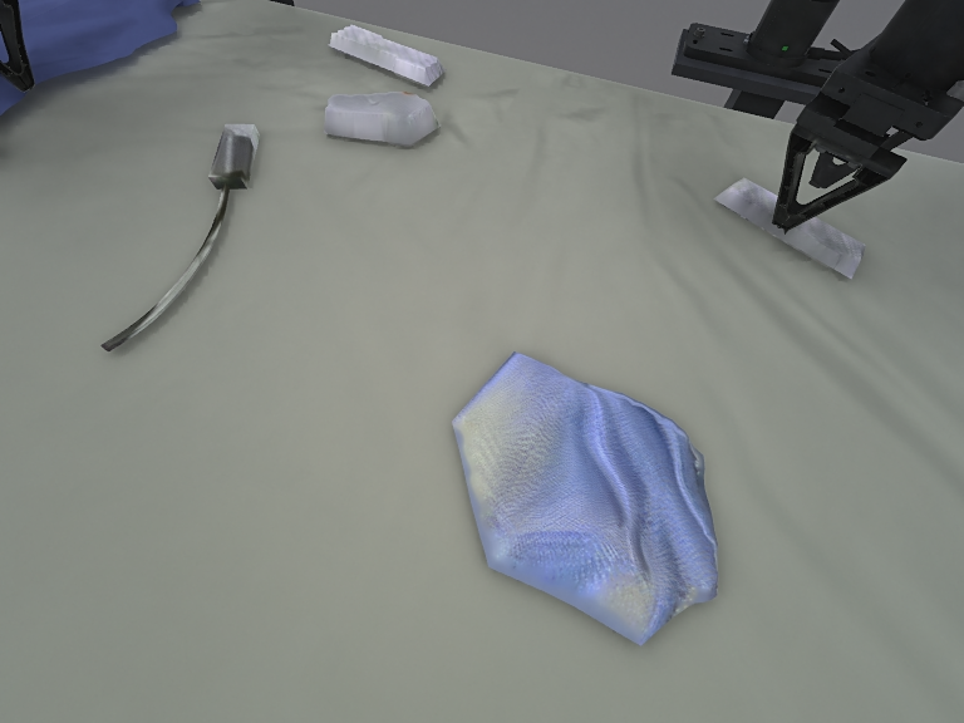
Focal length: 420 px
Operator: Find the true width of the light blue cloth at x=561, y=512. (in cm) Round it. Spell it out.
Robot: Fifteen centimetres.
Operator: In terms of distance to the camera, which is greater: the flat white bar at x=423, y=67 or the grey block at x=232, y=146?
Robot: The flat white bar.
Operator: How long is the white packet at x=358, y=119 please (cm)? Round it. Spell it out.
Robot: Ten centimetres.
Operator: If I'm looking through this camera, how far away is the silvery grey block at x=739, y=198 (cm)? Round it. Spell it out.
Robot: Thirty-six centimetres.
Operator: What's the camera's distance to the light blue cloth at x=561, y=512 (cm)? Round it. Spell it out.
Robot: Twenty-two centimetres.
